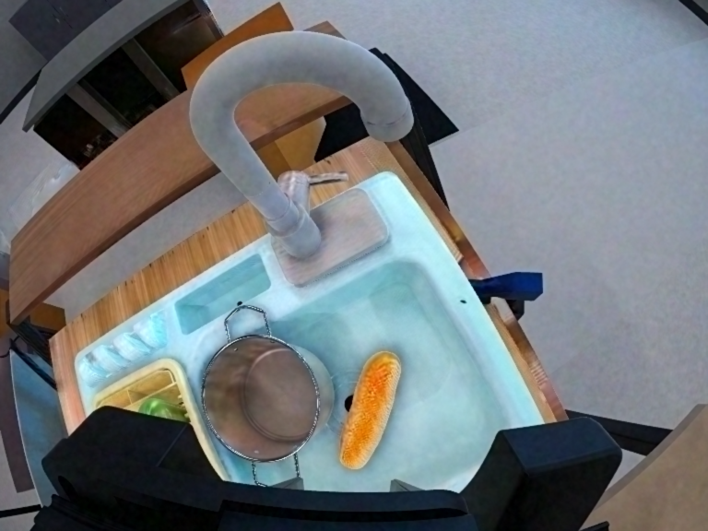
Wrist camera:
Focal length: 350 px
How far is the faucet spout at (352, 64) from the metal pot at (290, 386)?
approx. 27 centimeters
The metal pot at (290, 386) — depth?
approx. 29 centimeters
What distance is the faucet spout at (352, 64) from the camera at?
approx. 10 centimeters
